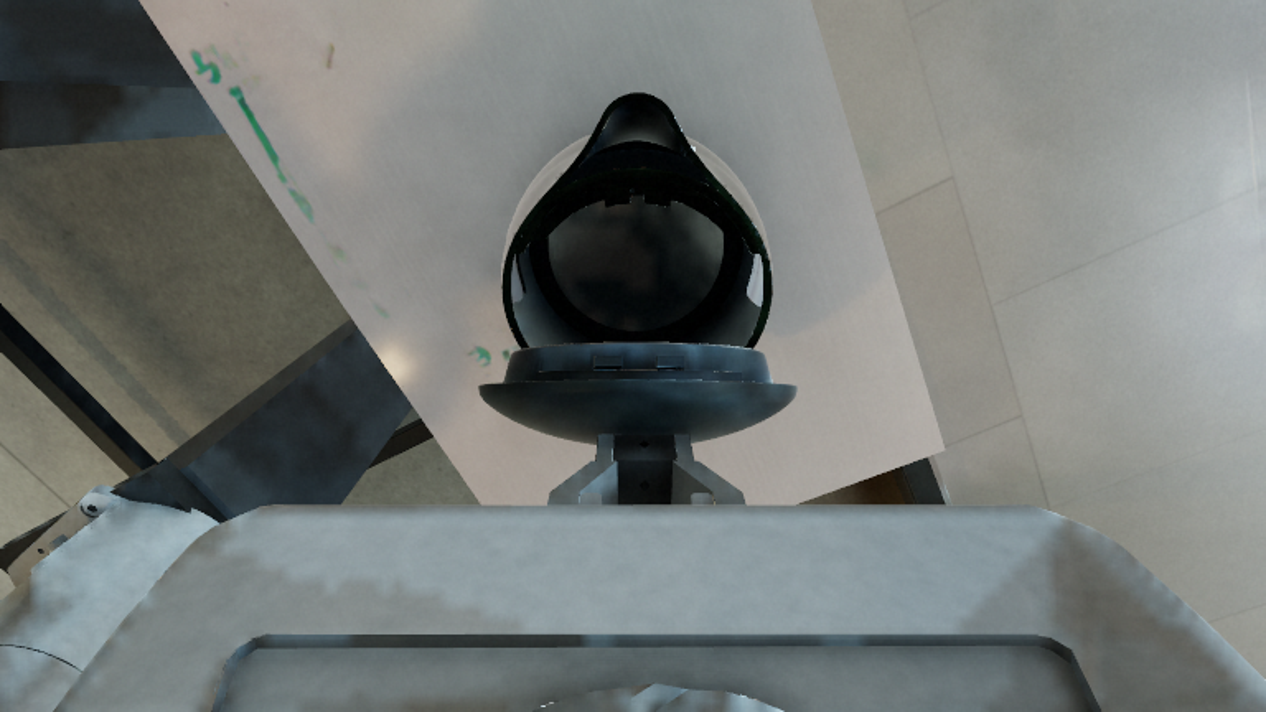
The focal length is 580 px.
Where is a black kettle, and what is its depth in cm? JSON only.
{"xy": [615, 299], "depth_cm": 42.9}
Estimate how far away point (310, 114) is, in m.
0.41
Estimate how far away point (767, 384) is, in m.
0.17
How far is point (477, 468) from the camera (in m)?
0.52
